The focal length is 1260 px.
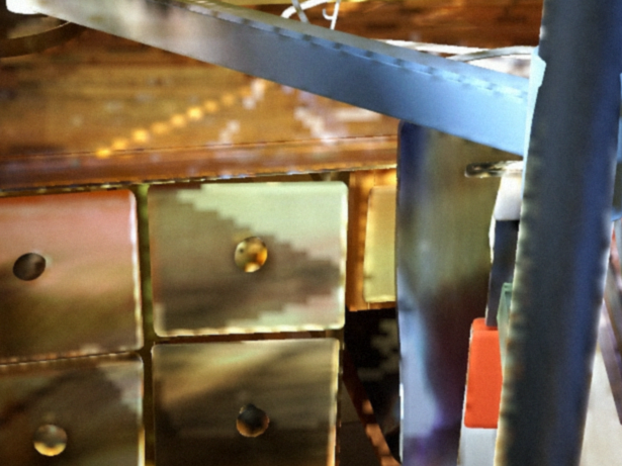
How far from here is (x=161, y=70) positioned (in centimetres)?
121.3

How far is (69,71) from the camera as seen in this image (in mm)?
1203

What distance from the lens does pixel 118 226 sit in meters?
1.04

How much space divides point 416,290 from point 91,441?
1.042 ft

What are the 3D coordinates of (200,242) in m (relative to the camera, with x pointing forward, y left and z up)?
(1.069, 0.093, -0.008)

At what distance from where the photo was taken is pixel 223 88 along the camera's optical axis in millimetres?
1166

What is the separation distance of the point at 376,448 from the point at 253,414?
240 mm

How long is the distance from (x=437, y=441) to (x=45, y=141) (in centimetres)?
45.5

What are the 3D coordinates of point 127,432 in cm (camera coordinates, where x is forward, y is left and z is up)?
(112.4, 16.3, -17.8)

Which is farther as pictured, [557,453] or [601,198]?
[557,453]

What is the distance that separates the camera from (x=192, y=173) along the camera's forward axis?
101.7cm

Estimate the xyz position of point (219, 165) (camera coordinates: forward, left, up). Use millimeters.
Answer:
(1020, 74, 55)

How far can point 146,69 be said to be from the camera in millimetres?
1215

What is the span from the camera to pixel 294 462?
1181mm

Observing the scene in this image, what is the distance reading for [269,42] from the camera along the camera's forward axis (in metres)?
0.55

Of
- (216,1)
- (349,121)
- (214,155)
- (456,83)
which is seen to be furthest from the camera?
(349,121)

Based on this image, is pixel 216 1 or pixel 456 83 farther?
pixel 216 1

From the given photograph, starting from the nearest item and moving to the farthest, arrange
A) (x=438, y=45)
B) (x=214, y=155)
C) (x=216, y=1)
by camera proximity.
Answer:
(x=216, y=1), (x=214, y=155), (x=438, y=45)

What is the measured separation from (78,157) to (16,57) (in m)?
0.29

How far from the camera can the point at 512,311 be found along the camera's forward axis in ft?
1.62

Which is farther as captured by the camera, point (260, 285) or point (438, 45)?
point (438, 45)

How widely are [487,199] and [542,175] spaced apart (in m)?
0.56

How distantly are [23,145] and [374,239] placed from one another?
1.018 feet
